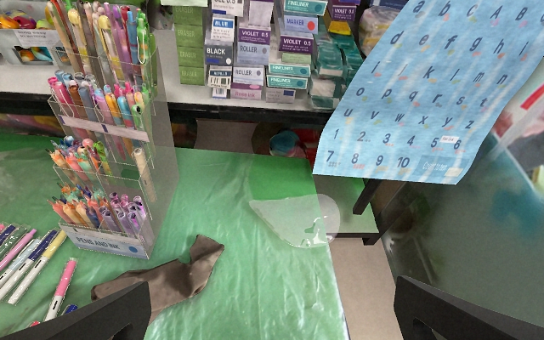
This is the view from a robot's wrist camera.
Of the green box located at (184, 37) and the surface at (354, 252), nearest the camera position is the green box located at (184, 37).
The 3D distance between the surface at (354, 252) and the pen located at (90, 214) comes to 37.9 inches.
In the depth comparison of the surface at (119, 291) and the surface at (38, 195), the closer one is the surface at (119, 291).
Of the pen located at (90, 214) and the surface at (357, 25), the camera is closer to the pen located at (90, 214).
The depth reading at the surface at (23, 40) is 22.0 inches.
